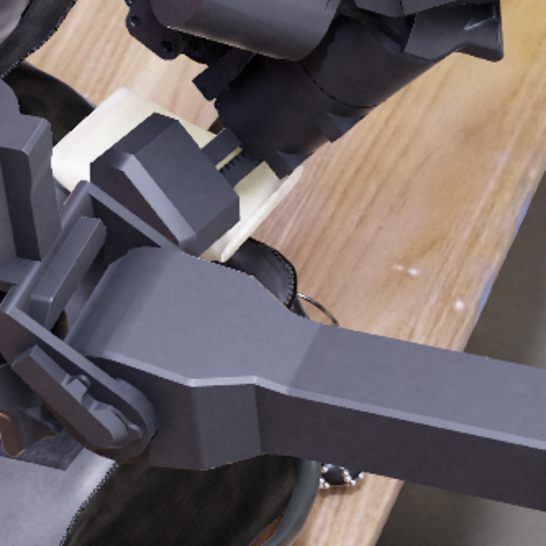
Input: Can you estimate how far the spot at pixel [315, 54] is from the spot at pixel [50, 346]?
[a] 0.61 metres
[b] 0.30 metres
Output: b
Input: Can you estimate how far the spot at pixel [361, 199] is from the spot at pixel [194, 366]?
[a] 0.66 metres
[b] 1.40 metres
Output: a
Input: Can you estimate how far the spot at pixel [358, 135] is from the spot at pixel [222, 72]?
[a] 0.98 metres
[b] 1.55 metres
[c] 0.39 metres
[d] 0.62 metres
Output: c
Input: Estimate the camera's range to the spot at pixel [82, 338].
[a] 0.79 metres
[b] 1.25 metres
Output: b
Input: depth from camera for the spot at pixel [358, 135]
[a] 1.93 metres
[b] 0.35 metres
[c] 1.09 metres
[d] 0.62 metres
Output: a
Input: Find the depth of the spot at pixel [50, 346].
[a] 4.94 metres
[b] 9.85 metres
[c] 1.24 metres
[d] 2.48 metres
Output: c
